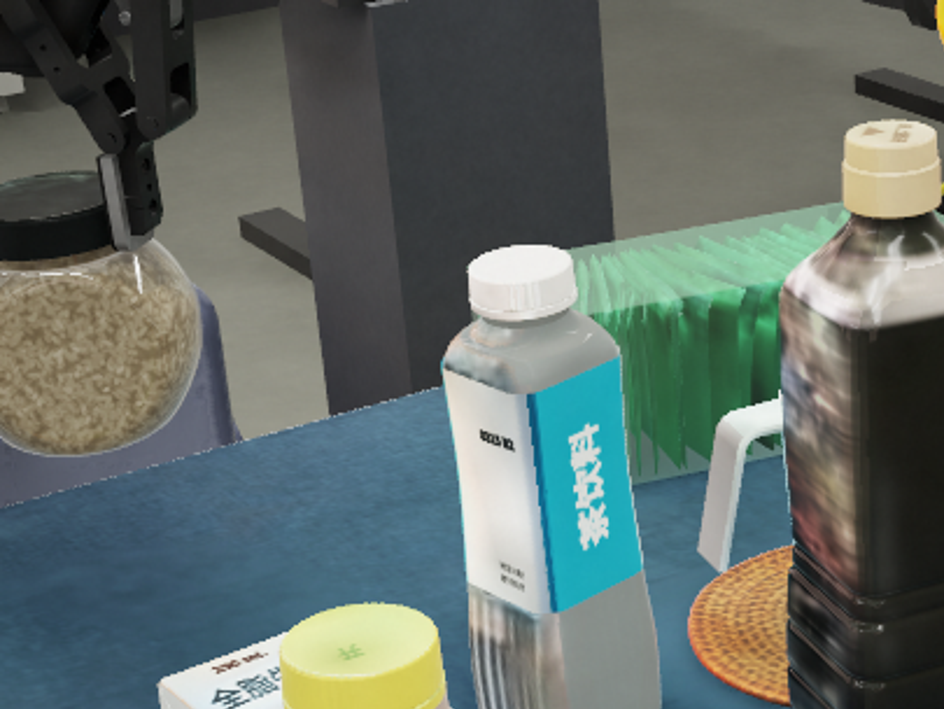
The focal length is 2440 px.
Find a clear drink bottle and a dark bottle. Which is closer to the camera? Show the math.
Clear drink bottle: at (544, 577), depth ≈ 91.2 cm
Dark bottle: at (886, 299), depth ≈ 79.3 cm
Depths: 79.3 < 91.2
Closer to the camera: dark bottle
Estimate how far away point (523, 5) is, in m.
1.376
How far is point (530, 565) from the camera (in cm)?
91.1
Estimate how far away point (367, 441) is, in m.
1.255
